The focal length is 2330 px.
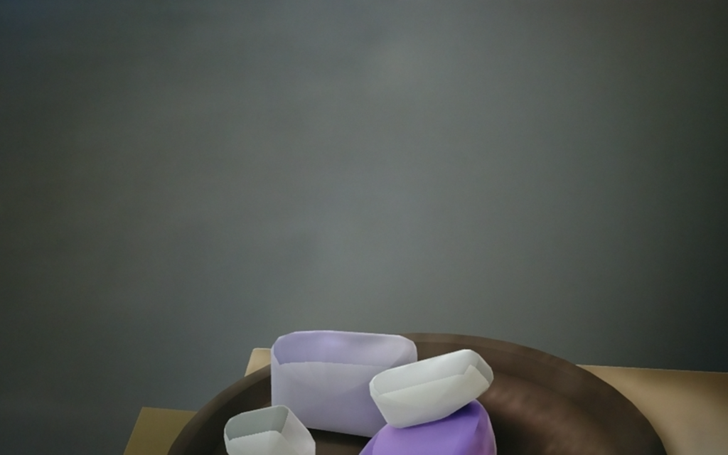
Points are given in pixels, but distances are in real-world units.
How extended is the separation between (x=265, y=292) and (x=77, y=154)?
1.169 feet

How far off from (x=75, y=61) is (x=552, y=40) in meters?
0.586

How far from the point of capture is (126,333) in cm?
246.7

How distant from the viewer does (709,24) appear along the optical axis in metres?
2.818

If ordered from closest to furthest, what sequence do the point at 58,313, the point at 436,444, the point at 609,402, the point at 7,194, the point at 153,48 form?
1. the point at 436,444
2. the point at 609,402
3. the point at 58,313
4. the point at 7,194
5. the point at 153,48

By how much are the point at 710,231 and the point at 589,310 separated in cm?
18.1

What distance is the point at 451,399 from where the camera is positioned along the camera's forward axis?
1289mm

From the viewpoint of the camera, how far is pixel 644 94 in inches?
106.98

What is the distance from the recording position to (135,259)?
2562 mm

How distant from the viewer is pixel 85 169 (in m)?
2.700

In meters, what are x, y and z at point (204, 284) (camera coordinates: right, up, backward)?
(-0.172, -0.061, -2.520)

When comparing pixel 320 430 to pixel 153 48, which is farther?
pixel 153 48

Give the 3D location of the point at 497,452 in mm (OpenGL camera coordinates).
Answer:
(78, -131, -1359)

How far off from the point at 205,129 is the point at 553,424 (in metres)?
1.419

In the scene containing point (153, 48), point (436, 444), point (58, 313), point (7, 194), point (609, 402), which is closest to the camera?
point (436, 444)

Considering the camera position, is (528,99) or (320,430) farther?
(528,99)

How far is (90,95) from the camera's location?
281.6 centimetres

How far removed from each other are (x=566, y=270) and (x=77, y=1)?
836mm

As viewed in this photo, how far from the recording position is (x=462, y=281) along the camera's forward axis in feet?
8.154

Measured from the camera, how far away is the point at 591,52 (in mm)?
2793

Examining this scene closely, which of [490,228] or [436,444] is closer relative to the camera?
[436,444]

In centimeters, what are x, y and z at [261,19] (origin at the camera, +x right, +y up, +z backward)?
(-12.8, 26.0, -291.3)

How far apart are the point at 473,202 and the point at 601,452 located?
1247mm
